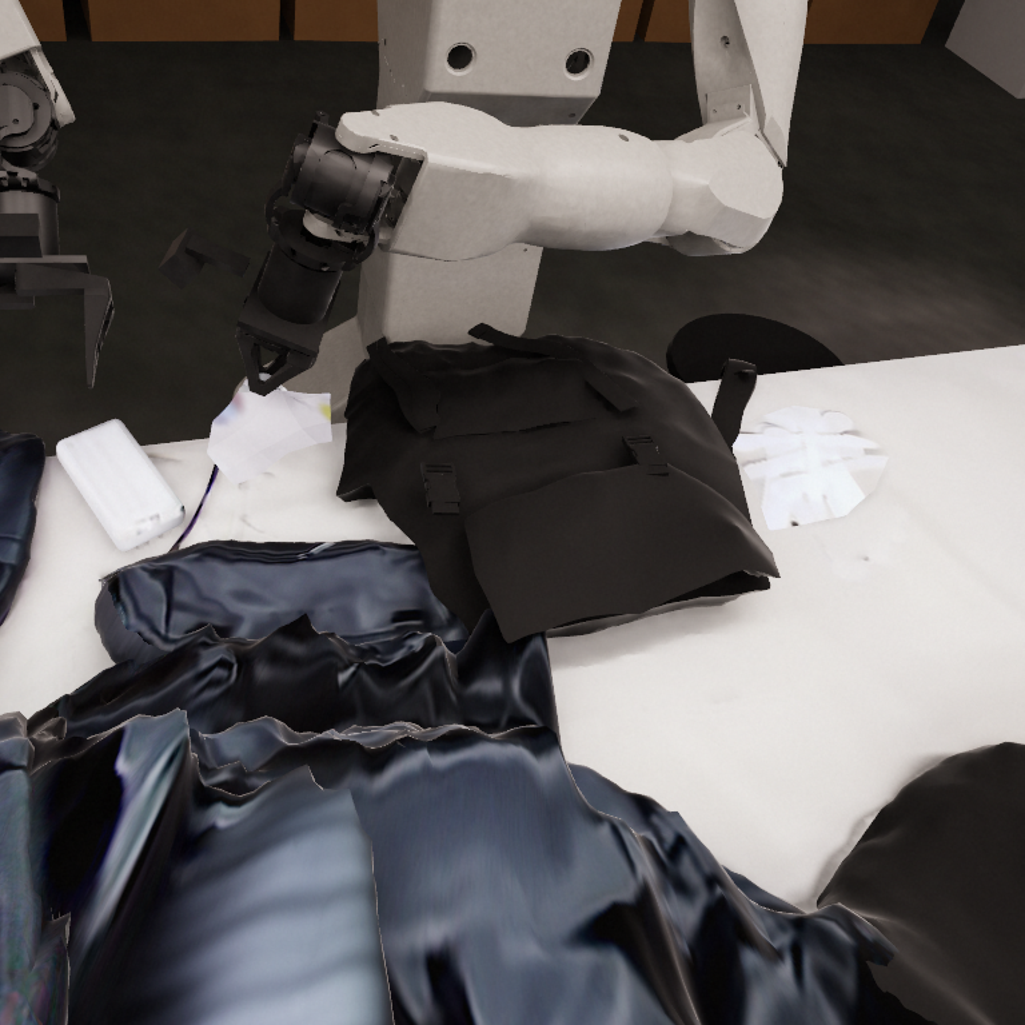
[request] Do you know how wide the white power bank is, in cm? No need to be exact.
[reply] ~7 cm.
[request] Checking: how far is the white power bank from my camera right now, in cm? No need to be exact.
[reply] ~107 cm.
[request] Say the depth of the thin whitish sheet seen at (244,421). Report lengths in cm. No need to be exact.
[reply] ~99 cm.
